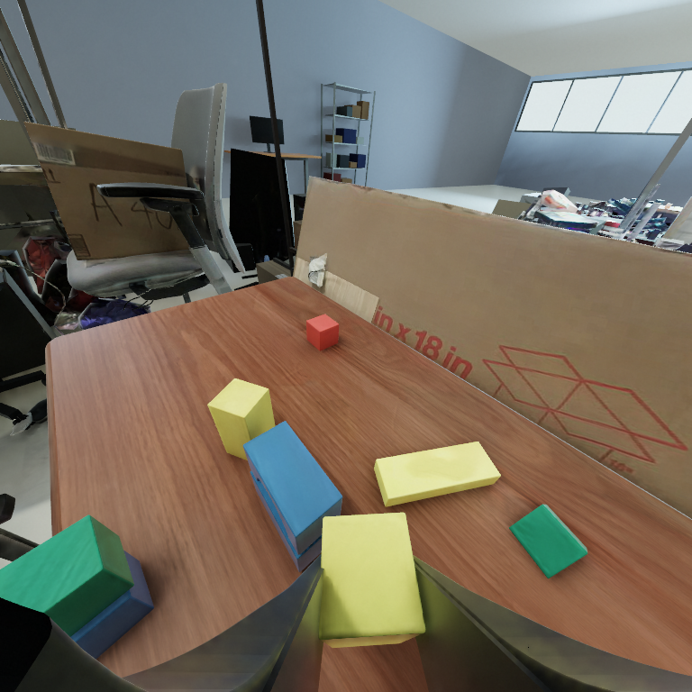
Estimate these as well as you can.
I'd like the distance from the camera to the surface at (568, 617). Spell it out.
Answer:
one hundred forty-eight millimetres
I'd like the distance from the camera to the yellow flat block seen at (401, 481). Spell it out.
Answer:
one hundred eighty-seven millimetres
I'd like the distance from the camera to the grey chair seen at (203, 153). Spell it out.
Answer:
one thousand thirty-six millimetres
